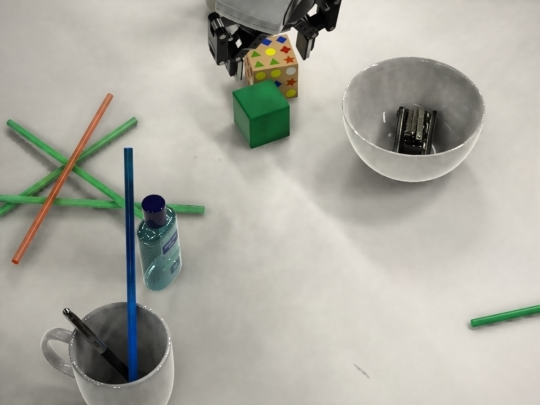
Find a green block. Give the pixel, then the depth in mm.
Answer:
(261, 115), 1261 mm

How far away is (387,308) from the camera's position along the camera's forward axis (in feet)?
3.772

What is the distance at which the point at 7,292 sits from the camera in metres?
1.170

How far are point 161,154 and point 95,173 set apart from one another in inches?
3.03

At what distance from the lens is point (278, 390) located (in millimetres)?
1090

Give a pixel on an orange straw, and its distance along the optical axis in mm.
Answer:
(83, 144), 1270 mm

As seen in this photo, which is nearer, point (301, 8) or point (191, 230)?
point (301, 8)

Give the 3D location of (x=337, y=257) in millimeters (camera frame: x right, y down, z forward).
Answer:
(71, 58, 1193)

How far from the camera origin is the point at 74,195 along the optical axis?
1.254m

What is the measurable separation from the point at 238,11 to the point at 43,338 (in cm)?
34.6

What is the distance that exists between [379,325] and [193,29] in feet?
1.622

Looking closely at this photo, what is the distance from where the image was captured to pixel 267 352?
1.118 metres

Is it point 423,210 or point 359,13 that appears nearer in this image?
point 423,210

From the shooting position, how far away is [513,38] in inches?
55.56

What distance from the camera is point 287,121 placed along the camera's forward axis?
50.64 inches

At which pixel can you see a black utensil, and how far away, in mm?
(106,352), 1030 mm

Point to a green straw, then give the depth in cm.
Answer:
[94,202], 123.0 cm

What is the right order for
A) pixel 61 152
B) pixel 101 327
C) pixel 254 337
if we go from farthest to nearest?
pixel 61 152
pixel 254 337
pixel 101 327

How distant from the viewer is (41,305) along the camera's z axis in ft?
3.801

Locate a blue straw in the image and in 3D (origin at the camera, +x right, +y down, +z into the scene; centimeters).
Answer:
[134, 355], at (-12.3, 13.9, 103.6)

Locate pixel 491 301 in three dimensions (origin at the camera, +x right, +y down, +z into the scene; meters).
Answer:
(0.224, 0.101, 1.153)

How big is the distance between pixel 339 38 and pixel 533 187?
0.321 m
